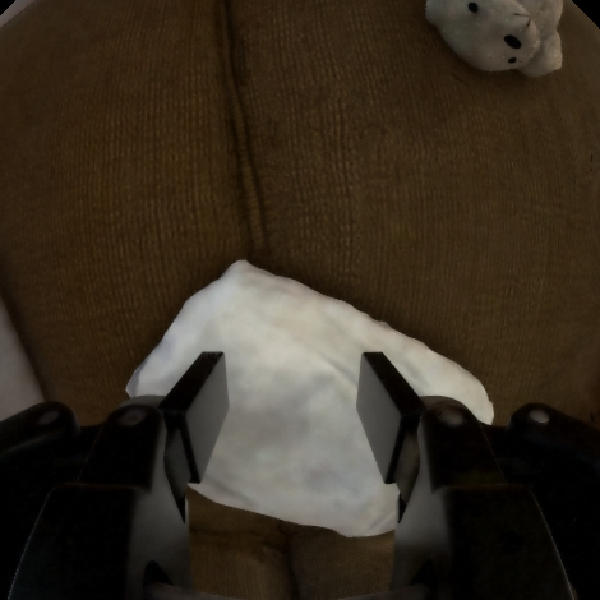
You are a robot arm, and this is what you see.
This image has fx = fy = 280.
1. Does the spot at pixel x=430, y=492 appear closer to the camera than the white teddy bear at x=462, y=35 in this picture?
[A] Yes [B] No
A
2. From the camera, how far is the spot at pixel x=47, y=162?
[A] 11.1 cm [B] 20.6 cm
A
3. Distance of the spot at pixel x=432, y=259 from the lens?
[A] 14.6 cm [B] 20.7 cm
A
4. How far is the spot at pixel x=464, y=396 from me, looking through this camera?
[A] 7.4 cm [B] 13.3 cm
B
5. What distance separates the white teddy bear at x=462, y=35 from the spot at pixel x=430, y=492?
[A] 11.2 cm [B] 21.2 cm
B
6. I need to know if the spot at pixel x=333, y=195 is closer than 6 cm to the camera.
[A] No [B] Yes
A
